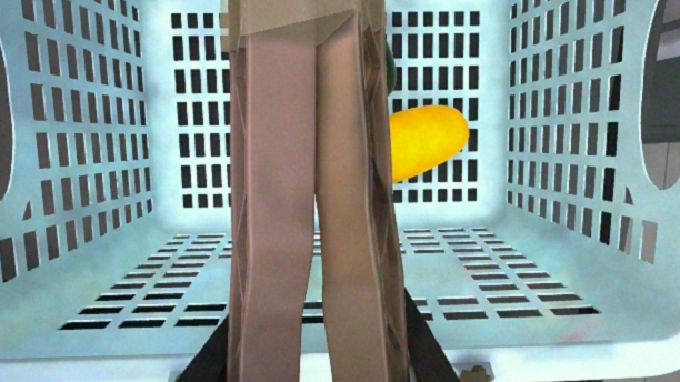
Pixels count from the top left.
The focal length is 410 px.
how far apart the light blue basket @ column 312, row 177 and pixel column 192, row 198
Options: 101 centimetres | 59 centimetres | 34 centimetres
34 centimetres
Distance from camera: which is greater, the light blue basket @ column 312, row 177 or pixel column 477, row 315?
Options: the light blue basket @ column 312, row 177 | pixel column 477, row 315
pixel column 477, row 315
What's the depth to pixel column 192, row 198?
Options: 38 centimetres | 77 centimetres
38 centimetres
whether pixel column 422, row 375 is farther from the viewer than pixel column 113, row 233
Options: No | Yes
No
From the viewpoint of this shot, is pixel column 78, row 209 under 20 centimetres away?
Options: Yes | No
No
